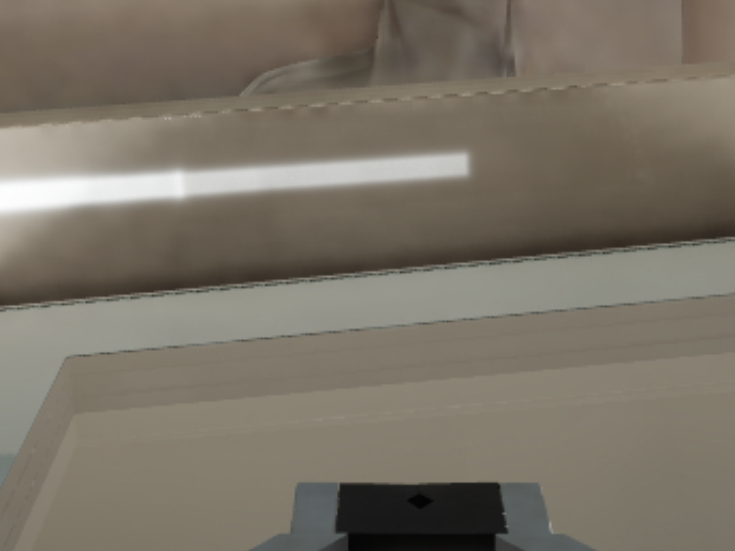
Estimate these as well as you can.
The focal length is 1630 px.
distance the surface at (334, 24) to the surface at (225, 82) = 8.6 centimeters.
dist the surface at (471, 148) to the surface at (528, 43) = 50.8 centimeters.
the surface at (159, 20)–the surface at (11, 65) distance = 10.8 centimeters.
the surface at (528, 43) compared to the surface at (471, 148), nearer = The surface at (471, 148).
